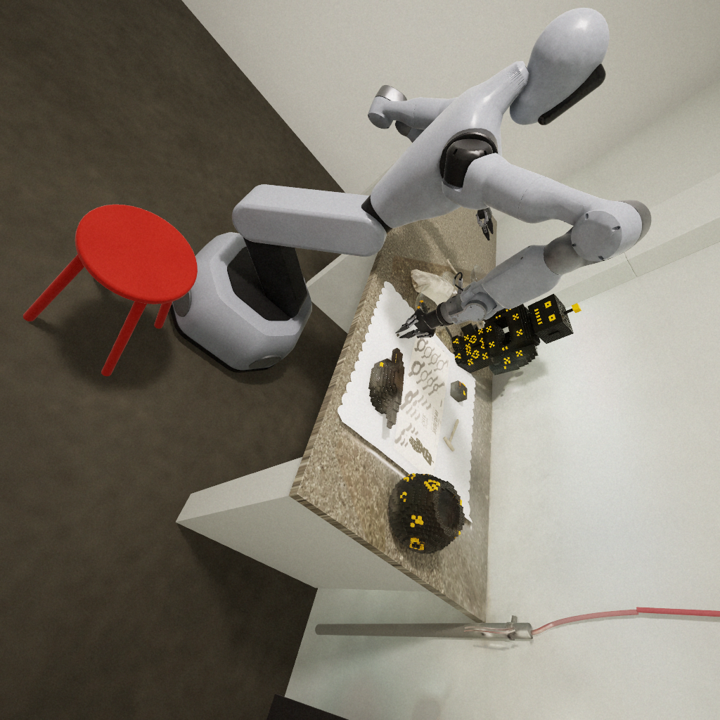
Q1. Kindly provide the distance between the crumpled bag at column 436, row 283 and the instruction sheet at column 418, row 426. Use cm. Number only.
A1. 58.1

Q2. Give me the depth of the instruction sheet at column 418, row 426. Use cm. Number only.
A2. 110.6

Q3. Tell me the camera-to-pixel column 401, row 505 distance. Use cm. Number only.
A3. 86.7

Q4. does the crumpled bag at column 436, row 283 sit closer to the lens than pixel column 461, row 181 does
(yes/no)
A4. No

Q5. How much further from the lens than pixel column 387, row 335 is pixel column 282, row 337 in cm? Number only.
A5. 32.7

